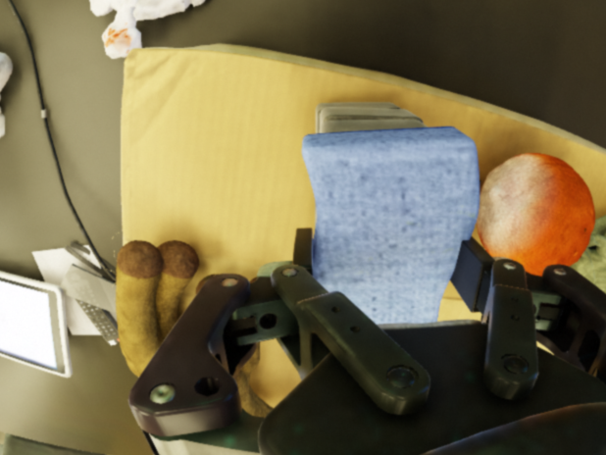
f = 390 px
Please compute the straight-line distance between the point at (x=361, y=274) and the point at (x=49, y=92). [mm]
543
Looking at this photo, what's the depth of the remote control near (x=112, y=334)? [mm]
633
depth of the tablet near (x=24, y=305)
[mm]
569
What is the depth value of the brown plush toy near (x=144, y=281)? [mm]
236
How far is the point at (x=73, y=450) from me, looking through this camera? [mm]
980
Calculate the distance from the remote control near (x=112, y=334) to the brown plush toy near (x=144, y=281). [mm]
495
